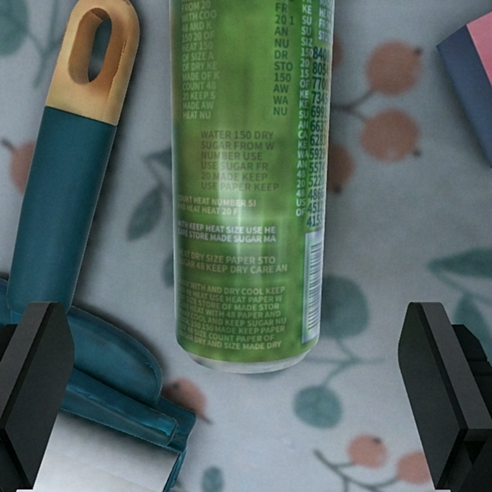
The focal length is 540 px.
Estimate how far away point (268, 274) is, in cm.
17.9
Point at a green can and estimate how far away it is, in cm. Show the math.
Location: (250, 293)
Endpoints: (172, 186), (325, 186)
Apparent size = 325 - 172 = 153 px
True size ≈ 5.4 cm
Distance from the camera = focal length × true size / apparent size = 540 × 5.4 / 153 = 19.1 cm
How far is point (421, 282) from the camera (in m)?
0.228
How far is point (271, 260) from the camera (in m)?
0.179
